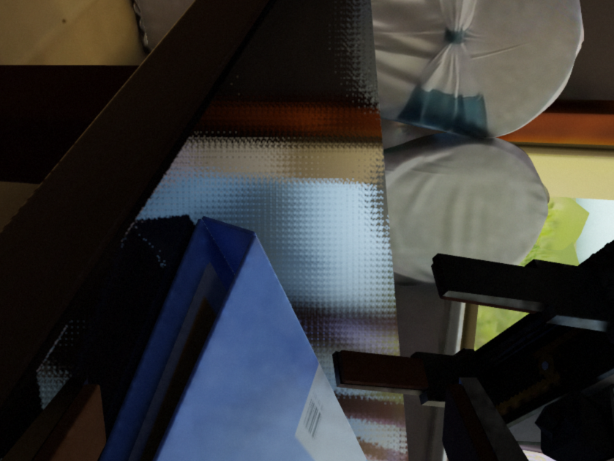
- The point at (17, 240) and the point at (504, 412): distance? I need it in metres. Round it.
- 0.24m.
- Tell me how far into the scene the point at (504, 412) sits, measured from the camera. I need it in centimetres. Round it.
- 29cm.
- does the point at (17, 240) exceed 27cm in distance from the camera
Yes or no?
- No.
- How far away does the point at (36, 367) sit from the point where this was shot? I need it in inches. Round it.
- 5in.
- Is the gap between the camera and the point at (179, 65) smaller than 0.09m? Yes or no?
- No.
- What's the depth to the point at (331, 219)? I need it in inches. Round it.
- 13in.
